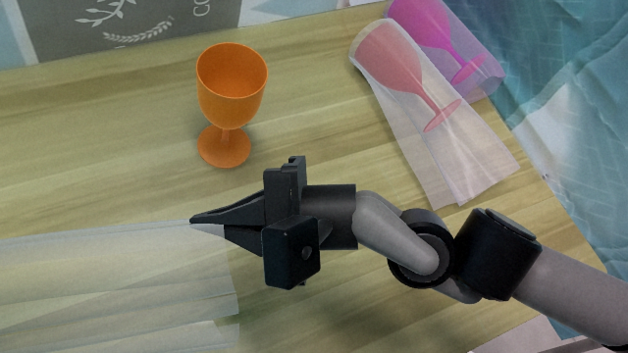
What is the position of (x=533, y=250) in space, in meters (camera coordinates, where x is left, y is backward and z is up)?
(-0.173, -0.399, -0.058)

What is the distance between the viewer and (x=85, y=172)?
663mm

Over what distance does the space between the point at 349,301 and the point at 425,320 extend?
104mm

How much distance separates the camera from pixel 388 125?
2.645 feet

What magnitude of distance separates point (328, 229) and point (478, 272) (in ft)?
0.412

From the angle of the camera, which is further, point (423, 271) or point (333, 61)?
point (333, 61)

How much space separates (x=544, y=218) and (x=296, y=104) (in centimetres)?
42.3

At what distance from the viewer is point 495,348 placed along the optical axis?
1.452m

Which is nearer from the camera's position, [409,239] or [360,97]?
[409,239]

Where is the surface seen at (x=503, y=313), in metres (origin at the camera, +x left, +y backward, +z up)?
(-0.261, -0.694, -0.188)

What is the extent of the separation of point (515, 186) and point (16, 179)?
71.5 centimetres

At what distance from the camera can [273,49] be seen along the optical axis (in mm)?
830

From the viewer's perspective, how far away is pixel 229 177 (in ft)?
2.305

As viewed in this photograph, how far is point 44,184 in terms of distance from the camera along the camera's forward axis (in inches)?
25.31

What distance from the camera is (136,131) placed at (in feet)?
2.316

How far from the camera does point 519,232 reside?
0.402 metres

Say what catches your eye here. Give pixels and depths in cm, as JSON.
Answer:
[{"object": "translucent whitish plastic wrap", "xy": [383, 56], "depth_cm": 77.3}, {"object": "orange wine glass", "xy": [226, 83], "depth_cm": 65.3}]

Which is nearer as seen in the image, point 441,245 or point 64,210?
point 441,245
